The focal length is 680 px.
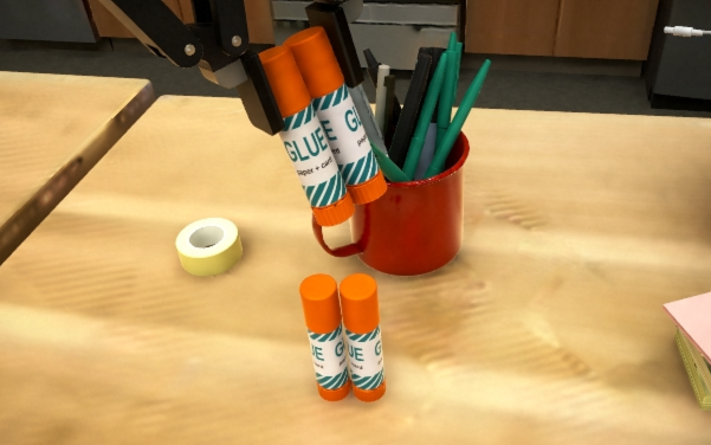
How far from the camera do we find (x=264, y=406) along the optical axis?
0.389 metres

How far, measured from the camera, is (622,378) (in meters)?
0.384

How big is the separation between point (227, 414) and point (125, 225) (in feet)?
0.702

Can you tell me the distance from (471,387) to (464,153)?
0.144m

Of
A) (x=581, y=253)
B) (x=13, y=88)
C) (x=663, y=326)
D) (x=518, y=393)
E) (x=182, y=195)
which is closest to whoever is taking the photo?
(x=518, y=393)

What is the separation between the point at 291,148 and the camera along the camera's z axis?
29.8cm

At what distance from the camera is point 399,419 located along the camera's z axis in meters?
0.375

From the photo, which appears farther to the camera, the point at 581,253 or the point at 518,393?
the point at 581,253

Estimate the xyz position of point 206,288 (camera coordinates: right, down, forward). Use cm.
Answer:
(-10.4, 4.6, 47.2)

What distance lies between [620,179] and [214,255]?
0.315 meters

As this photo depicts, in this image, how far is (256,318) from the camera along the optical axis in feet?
1.458

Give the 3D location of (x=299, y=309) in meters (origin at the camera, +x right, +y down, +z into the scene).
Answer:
(-0.037, 0.057, 0.448)

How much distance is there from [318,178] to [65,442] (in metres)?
0.220

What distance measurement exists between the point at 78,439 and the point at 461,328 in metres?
0.233

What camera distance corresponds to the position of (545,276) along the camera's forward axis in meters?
0.453

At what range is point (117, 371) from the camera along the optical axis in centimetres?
41.9

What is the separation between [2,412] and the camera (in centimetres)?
40.2

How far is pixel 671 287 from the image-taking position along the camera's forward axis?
0.436m

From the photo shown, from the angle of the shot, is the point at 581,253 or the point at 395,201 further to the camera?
the point at 581,253

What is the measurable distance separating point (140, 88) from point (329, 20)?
50.2cm

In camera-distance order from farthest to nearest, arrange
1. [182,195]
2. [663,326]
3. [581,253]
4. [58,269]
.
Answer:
[182,195], [58,269], [581,253], [663,326]

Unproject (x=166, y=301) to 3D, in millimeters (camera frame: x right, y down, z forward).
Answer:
(-130, 54, 465)
